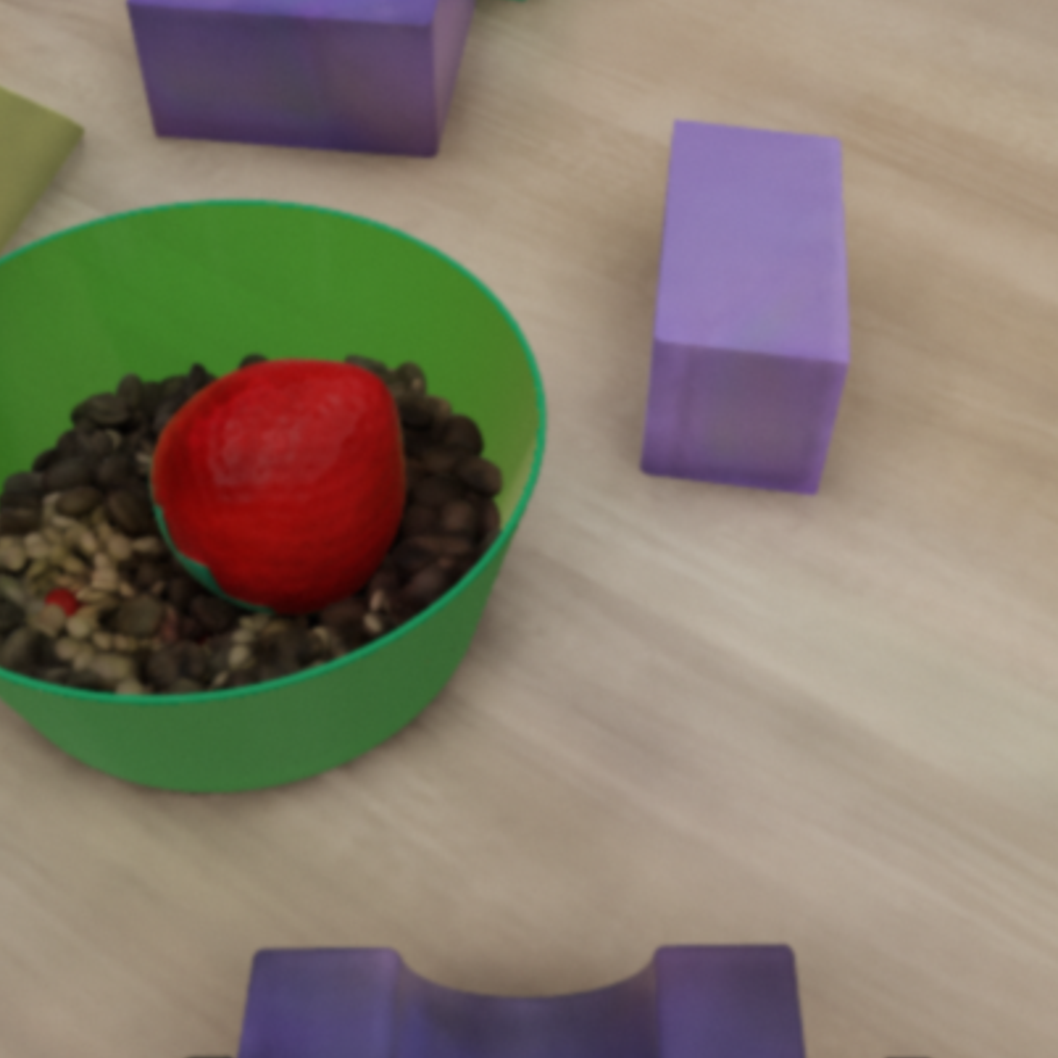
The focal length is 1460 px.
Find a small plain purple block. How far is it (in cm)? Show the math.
Location: (788, 314)
Edge pixels: (655, 298), (849, 317)
Apparent size = sqrt((849 - 655)^2 + (317 - 298)^2) = 195 px
Physical size: about 3.8 cm
Distance from the camera = focal length * physical size / apparent size = 1460 * 3.8 / 195 = 28.5 cm
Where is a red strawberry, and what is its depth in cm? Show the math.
Location: (253, 472)
Edge pixels: (150, 486), (405, 486)
Apparent size = 405 - 150 = 255 px
Physical size: about 4.5 cm
Distance from the camera = focal length * physical size / apparent size = 1460 * 4.5 / 255 = 25.8 cm
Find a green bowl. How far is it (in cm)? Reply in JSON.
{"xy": [282, 264], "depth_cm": 29.6}
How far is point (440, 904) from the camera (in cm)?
25.1
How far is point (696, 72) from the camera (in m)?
0.407
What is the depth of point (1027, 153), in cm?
38.7
